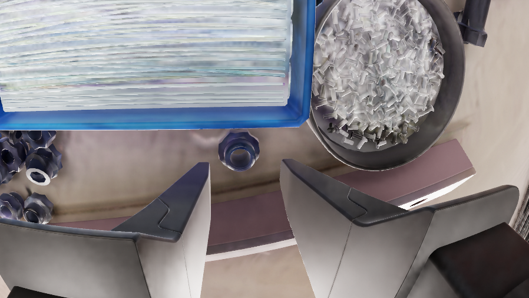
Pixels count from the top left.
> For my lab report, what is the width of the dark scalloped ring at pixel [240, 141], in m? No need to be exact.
About 0.02 m, judging by the image.
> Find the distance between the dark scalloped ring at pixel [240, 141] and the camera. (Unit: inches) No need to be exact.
The dark scalloped ring at pixel [240, 141] sits about 5 in away.
